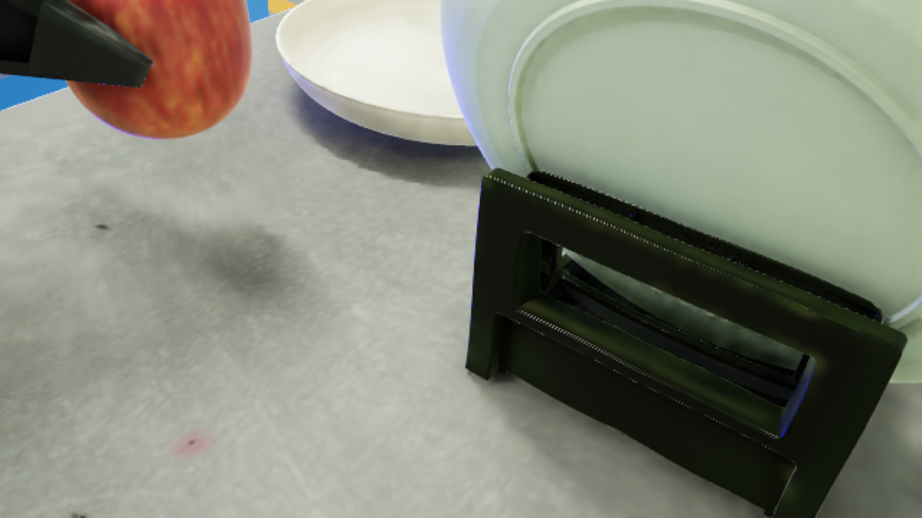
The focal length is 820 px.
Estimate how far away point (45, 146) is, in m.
0.39
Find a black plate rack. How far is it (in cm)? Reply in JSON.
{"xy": [598, 331], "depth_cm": 25.1}
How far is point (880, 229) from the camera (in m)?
0.18
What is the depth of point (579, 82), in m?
0.21
